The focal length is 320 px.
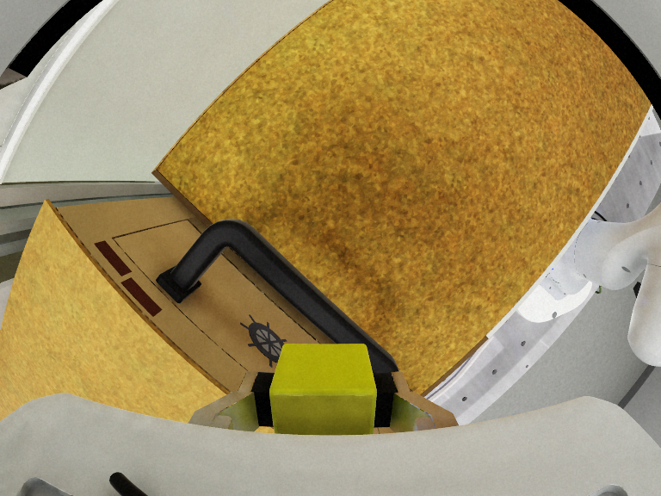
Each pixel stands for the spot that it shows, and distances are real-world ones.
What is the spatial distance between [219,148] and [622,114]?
65.0 cm

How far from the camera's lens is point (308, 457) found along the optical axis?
0.215 feet

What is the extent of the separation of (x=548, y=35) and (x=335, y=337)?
1.714 feet

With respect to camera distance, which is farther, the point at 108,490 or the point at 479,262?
the point at 479,262

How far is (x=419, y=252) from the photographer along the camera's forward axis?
38.2 centimetres

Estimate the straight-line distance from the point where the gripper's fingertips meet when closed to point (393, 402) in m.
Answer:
0.032

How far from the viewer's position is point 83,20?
0.117 metres

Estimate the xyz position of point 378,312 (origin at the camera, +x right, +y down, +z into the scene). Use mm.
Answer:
(61, 82, 394)

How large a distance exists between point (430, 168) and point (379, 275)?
0.481 feet

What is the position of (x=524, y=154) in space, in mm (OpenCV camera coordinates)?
(263, -126, 361)

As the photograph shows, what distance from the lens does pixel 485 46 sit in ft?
1.093

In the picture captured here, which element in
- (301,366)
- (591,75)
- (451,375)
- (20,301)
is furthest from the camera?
(451,375)

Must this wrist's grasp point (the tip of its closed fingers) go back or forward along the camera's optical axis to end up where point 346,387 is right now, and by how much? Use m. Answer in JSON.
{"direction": "back", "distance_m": 0.028}

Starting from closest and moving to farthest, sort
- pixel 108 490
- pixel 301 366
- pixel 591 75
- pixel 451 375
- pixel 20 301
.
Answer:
pixel 108 490
pixel 301 366
pixel 20 301
pixel 591 75
pixel 451 375

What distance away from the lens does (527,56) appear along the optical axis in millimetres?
334

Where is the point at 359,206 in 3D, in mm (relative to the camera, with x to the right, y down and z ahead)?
(34, -49, 370)

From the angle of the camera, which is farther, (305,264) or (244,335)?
(305,264)

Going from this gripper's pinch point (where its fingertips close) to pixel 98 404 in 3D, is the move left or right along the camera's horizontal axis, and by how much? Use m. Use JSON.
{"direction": "left", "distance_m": 0.072}

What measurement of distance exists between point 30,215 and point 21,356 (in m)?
0.137

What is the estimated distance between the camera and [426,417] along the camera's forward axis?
0.089m

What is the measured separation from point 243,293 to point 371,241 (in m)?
0.161

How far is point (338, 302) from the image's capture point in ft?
1.282

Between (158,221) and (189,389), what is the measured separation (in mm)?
185

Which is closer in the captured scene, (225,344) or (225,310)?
(225,344)

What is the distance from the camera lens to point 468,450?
0.209 ft

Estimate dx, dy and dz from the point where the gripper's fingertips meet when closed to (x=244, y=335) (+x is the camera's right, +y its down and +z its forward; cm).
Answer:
(-7.6, 2.0, 14.6)

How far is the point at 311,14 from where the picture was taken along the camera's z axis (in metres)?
0.324
